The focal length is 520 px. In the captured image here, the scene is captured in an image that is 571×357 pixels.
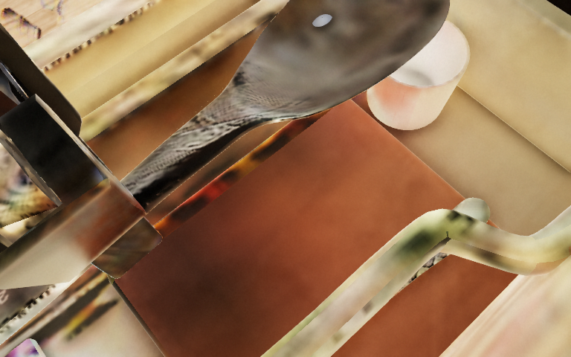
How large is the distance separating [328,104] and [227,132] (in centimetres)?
3.9

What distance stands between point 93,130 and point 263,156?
9.6 cm

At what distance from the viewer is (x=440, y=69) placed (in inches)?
12.82

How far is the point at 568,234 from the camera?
0.314 feet

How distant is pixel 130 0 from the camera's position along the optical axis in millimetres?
228

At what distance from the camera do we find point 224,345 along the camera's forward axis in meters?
0.250

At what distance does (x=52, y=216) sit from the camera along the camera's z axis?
3.30 inches

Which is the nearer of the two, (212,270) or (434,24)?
(434,24)

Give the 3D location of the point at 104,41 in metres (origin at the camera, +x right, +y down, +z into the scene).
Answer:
(-0.078, -0.059, 0.224)

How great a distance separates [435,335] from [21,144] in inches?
8.49

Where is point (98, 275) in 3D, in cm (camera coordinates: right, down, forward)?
(-10.4, 5.4, 29.0)

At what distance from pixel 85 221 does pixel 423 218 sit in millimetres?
63

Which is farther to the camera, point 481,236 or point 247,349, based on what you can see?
point 247,349

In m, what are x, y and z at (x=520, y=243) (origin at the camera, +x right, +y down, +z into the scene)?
(0.044, 0.012, 0.098)

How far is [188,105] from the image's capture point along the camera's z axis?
26.8 centimetres

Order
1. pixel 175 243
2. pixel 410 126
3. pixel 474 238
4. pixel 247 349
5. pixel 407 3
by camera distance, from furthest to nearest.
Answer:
pixel 410 126
pixel 175 243
pixel 247 349
pixel 407 3
pixel 474 238

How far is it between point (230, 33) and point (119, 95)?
6.2 centimetres

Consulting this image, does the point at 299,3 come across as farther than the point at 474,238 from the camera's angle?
Yes

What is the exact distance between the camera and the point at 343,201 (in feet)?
0.925

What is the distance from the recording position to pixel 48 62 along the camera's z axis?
0.213 m

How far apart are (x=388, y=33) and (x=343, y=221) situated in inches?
4.10

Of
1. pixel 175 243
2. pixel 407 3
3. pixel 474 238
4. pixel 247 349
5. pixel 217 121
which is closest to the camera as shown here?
pixel 474 238

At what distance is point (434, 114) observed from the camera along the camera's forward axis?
314 millimetres
